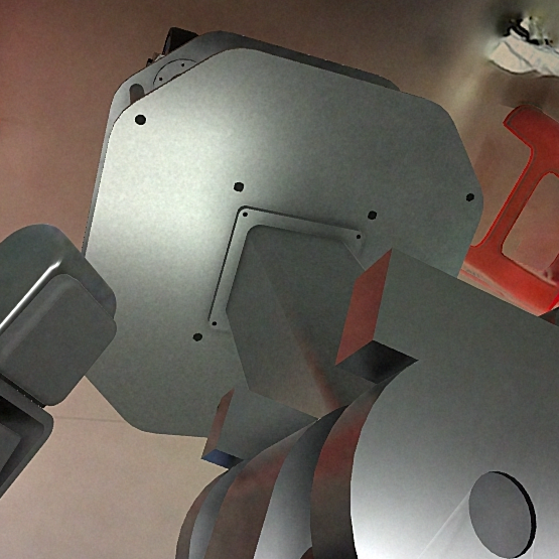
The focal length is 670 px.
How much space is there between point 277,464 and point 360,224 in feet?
2.90

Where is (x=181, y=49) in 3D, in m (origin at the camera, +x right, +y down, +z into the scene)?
(-0.136, -0.319, 0.925)

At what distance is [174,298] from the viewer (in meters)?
0.89

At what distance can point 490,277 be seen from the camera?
1275 mm

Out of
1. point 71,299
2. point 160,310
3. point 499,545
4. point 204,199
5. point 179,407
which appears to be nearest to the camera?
point 499,545

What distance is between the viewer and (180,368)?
94.3cm

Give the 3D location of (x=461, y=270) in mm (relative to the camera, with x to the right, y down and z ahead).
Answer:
(372, -19, 1362)

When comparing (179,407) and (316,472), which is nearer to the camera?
(316,472)

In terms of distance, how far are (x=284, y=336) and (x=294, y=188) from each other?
0.26 m

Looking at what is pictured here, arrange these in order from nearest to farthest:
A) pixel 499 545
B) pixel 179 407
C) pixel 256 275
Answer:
pixel 499 545 → pixel 256 275 → pixel 179 407

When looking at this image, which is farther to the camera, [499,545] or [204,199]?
[204,199]

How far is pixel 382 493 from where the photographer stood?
0.02 metres

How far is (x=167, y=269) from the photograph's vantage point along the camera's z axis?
0.87 metres

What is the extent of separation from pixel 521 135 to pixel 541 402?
136.6 cm

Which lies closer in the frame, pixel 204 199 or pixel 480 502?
pixel 480 502

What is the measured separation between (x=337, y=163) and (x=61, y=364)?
2.522 feet

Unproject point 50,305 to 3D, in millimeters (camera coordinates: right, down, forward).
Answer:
(-36, 4, 108)

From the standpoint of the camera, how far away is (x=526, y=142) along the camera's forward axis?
1.27 metres

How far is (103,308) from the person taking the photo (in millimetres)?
119

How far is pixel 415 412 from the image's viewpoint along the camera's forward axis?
2.5 centimetres

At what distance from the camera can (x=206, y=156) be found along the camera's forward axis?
81.8 centimetres

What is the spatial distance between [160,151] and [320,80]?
212 millimetres

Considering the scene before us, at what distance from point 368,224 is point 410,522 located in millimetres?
894
